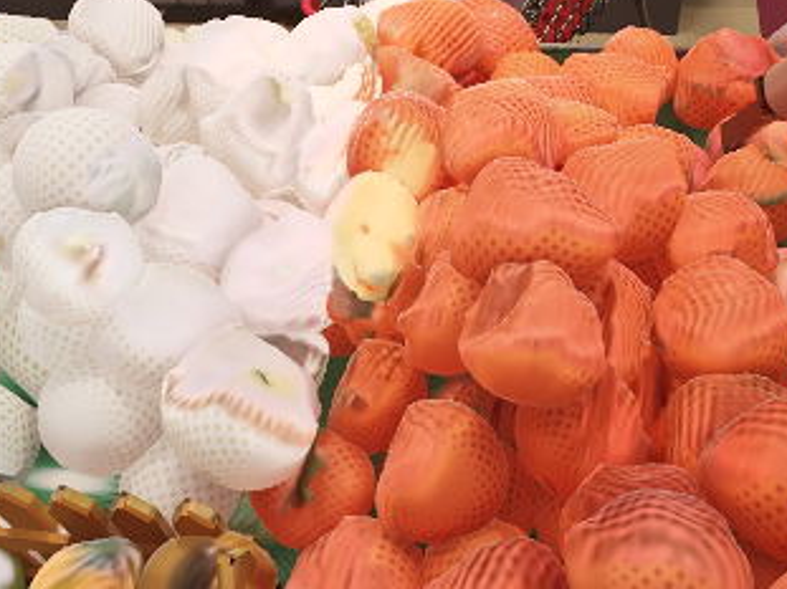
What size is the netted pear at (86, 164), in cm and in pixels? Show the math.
Physical size ≈ 9.8 cm
Edges: (13, 157), (161, 172)
Size in the image = √((161 − 13)² + (172 − 157)²) = 149 px
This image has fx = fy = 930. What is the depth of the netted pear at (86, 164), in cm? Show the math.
Distance from the camera = focal length × physical size ÷ size in the image = 930 × 9.8 ÷ 149 = 61.2 cm
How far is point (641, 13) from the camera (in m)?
2.046
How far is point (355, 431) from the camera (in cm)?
63.3
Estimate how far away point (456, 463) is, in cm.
55.9
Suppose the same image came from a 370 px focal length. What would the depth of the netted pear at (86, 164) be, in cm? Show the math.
Distance from the camera = focal length × physical size ÷ size in the image = 370 × 9.8 ÷ 149 = 24.3 cm
